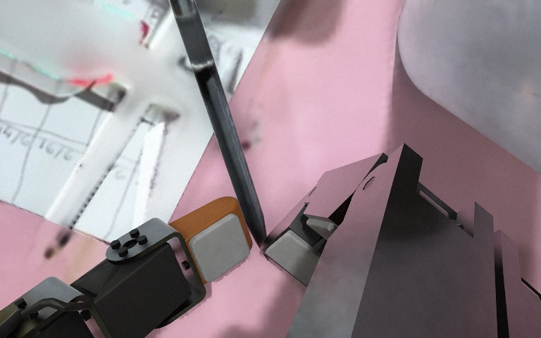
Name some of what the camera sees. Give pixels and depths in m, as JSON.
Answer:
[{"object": "dark writing utensil", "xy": [205, 78], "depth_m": 0.187}]

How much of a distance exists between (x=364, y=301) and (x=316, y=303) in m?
0.02

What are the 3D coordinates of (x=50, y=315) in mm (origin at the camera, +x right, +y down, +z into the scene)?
(-71, 47, 145)

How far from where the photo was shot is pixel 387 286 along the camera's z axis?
0.08m

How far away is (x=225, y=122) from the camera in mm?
194

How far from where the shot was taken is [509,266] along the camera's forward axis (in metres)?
0.11

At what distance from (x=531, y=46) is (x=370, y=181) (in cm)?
4.8

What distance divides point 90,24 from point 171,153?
2.54 inches

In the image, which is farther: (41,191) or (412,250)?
(41,191)

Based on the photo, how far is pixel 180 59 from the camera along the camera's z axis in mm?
194

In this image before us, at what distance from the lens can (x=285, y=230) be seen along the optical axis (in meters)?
0.18

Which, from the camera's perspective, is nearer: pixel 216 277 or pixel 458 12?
pixel 458 12

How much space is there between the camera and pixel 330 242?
0.11 metres

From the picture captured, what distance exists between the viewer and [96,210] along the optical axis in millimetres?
214

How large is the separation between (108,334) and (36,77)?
11.3 centimetres

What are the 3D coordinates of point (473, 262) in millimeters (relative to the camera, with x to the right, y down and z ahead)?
(45, 21, 100)

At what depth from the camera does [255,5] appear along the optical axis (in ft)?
0.62

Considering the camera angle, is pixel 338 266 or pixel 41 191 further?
pixel 41 191
